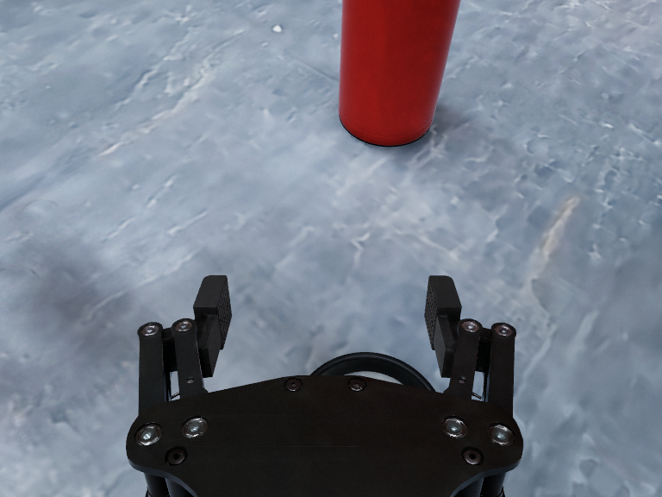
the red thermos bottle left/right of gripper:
right
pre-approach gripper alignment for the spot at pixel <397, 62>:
4 cm to the right, 5 cm up
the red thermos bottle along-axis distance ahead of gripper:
16 cm
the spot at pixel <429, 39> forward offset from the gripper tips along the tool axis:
15 cm
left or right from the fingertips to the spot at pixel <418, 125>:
right
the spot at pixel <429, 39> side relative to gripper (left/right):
right
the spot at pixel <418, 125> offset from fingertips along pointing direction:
18 cm
